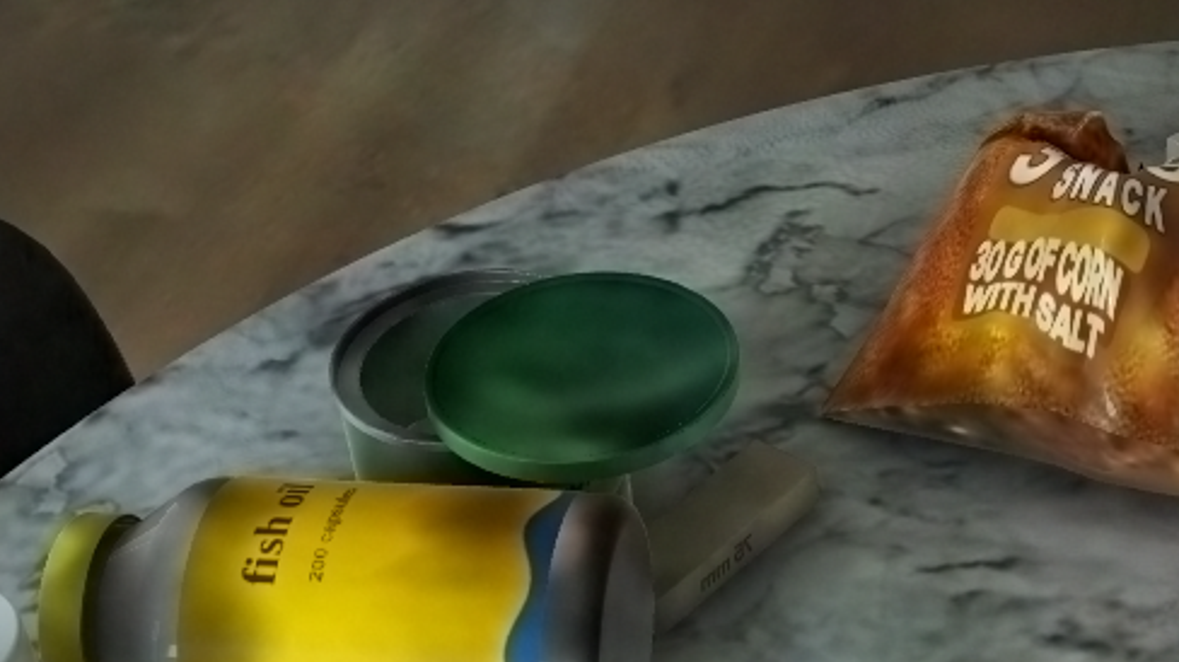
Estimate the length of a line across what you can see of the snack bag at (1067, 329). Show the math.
True span ≈ 10.3 cm
Edges: (1037, 461), (1113, 137)
Apparent span = √((1113 − 1037)² + (461 − 137)²) = 333 px
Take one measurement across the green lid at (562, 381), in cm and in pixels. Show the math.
True span ≈ 9.1 cm
Edges: (427, 408), (739, 346)
Apparent span = √((739 − 427)² + (408 − 346)²) = 318 px
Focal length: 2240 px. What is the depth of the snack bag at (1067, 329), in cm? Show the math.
Distance = focal length × true span / apparent span = 2240 × 10.3 / 333 = 69.3 cm
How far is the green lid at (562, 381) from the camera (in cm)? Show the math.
Distance = focal length × true span / apparent span = 2240 × 9.1 / 318 = 64.1 cm
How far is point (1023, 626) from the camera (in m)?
0.641
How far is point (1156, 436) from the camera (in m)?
0.645
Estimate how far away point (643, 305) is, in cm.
66.3
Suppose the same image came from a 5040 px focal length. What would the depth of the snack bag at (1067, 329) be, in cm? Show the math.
Distance = focal length × true span / apparent span = 5040 × 10.3 / 333 = 155.9 cm
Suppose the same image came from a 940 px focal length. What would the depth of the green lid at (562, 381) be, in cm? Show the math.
Distance = focal length × true span / apparent span = 940 × 9.1 / 318 = 26.9 cm
